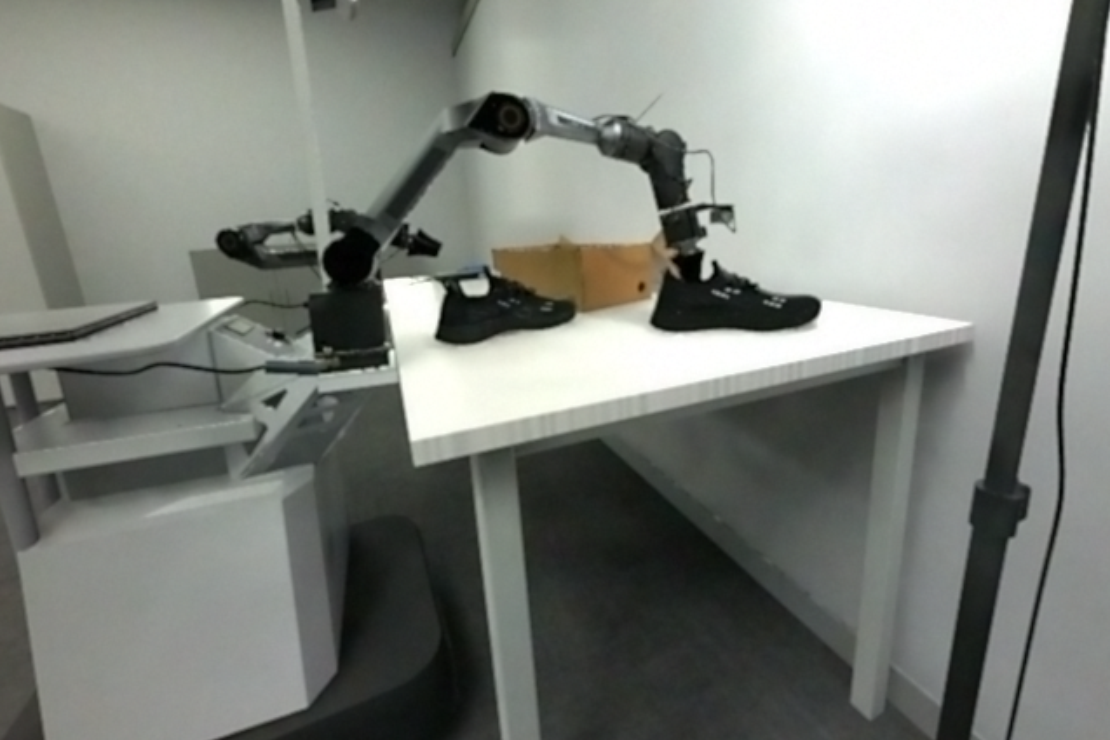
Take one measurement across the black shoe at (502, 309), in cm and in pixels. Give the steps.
Actual size ~ 10.7 cm
Endpoints: (495, 269), (507, 332)
Apparent size = sqrt((507 - 495)**2 + (332 - 269)**2) = 64 px
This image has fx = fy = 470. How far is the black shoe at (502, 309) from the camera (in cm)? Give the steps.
Depth = focal length * actual size / apparent size = 470 * 10.7 / 64 = 78.6 cm
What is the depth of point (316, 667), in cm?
78.2
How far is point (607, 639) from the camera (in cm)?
107.9
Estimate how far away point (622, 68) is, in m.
1.536
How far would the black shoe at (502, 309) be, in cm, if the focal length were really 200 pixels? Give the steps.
Depth = focal length * actual size / apparent size = 200 * 10.7 / 64 = 33.4 cm
